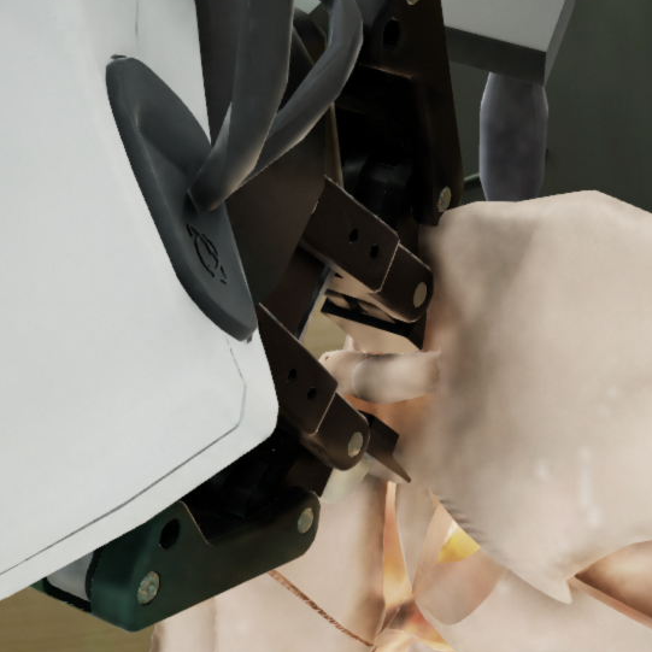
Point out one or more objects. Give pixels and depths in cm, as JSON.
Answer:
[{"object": "peach cloth", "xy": [556, 524], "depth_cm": 30.8}]

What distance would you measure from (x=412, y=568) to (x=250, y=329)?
0.628ft

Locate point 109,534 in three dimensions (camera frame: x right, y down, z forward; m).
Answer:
(-0.024, 0.023, 0.197)

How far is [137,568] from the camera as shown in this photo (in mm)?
305

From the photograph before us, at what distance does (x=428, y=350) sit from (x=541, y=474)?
69mm

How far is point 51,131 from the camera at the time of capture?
191 mm

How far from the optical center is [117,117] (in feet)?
0.632

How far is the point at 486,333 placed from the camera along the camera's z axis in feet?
1.112

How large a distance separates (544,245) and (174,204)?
146 millimetres

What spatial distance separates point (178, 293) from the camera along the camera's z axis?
18.7 centimetres

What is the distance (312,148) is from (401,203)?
0.085 m

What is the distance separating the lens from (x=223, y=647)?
416 mm

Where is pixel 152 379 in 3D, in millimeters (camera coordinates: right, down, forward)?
(-18, 5, 185)

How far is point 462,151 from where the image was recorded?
5.031 feet

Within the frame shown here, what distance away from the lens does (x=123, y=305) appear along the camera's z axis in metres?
0.186
